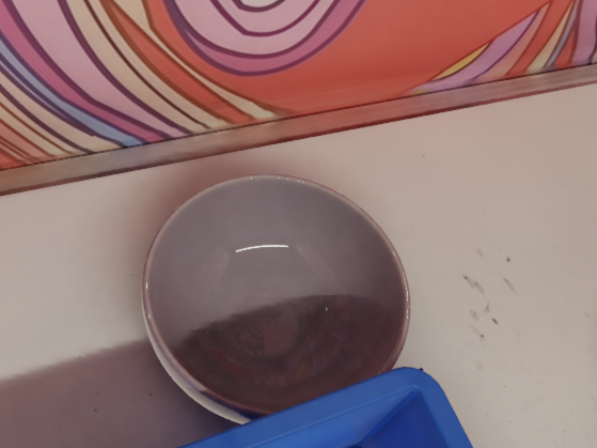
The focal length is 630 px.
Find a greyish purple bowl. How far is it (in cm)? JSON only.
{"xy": [250, 275], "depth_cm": 42.3}
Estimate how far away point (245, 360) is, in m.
0.39
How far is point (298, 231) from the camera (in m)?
0.42
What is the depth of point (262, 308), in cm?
41.4
